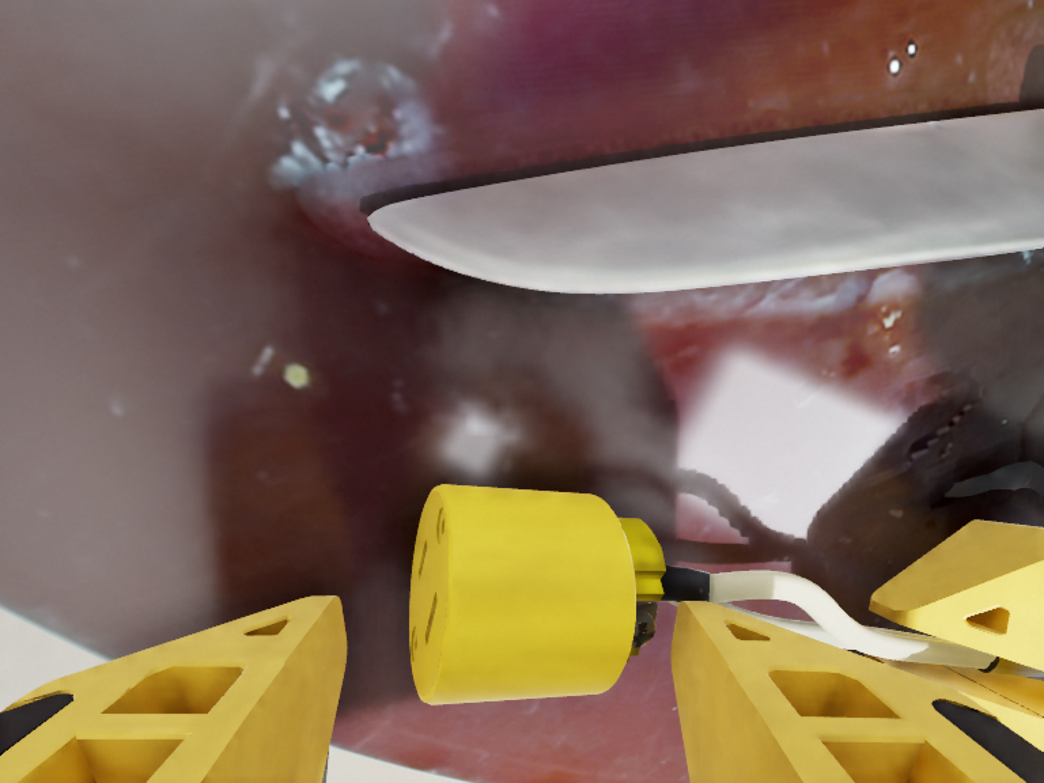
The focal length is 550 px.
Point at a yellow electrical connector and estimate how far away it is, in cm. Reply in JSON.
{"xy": [500, 568], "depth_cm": 7.4}
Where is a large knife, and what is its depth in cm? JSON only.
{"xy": [679, 211], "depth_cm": 8.6}
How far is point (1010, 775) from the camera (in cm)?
5.0
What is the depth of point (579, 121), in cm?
9.1
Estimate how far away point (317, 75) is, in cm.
8.0
